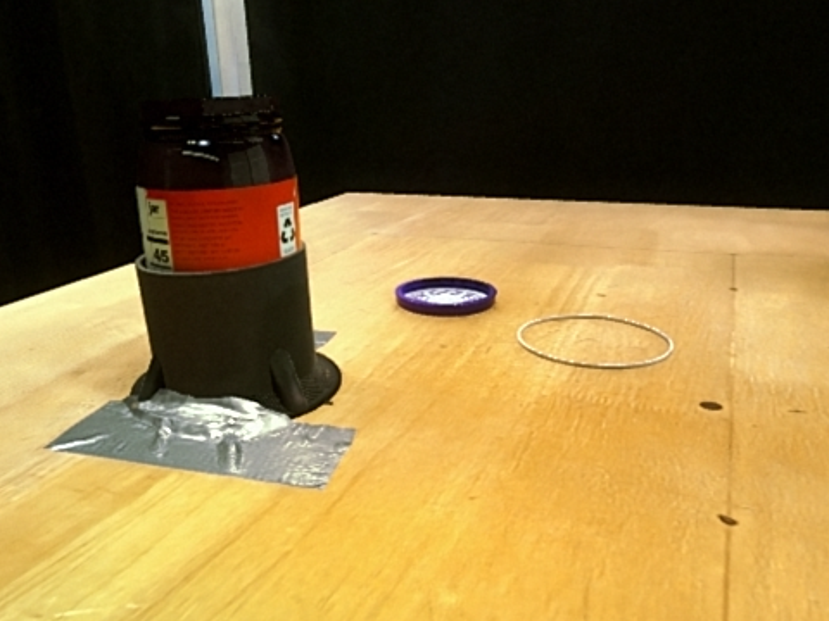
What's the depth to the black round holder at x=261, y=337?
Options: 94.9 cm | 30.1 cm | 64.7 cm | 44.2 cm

30.1 cm

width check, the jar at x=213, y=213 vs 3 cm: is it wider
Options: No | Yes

Yes

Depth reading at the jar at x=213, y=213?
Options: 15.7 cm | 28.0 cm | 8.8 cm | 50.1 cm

28.0 cm

